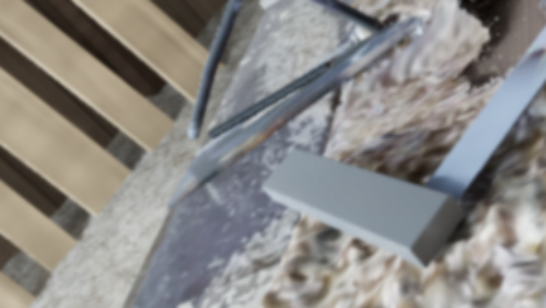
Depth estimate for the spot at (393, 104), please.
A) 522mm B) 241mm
A) 522mm
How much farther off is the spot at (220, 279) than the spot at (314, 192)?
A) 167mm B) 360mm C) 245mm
B) 360mm
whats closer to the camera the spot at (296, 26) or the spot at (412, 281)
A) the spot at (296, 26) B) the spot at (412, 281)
B) the spot at (412, 281)
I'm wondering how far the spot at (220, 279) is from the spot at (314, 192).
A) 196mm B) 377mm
B) 377mm
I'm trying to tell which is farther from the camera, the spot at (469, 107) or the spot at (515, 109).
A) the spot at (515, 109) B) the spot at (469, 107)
B) the spot at (469, 107)
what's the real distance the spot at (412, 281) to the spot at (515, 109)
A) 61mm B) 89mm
B) 89mm
